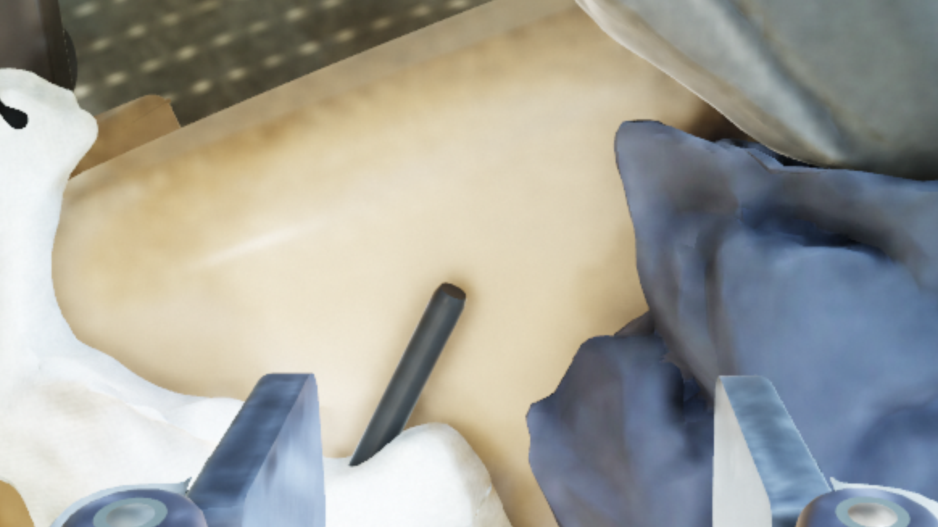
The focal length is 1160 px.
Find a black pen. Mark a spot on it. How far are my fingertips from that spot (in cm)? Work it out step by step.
Where the fingertips would meet: at (518, 440), depth: about 14.6 cm
Black pen: at (376, 439), depth: about 37.3 cm
Ahead = object depth - fingertip depth = 37.3 - 14.6 = 22.7 cm
Right of the fingertips: about -5.3 cm
Down from the fingertips: about 6.3 cm
Distance = sqrt(ahead^2 + right^2 + down^2) = sqrt(22.7^2 + (-5.3)^2 + 6.3^2) = 24.1 cm
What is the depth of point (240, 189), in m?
0.375
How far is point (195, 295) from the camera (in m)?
0.374
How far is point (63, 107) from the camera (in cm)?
40.7
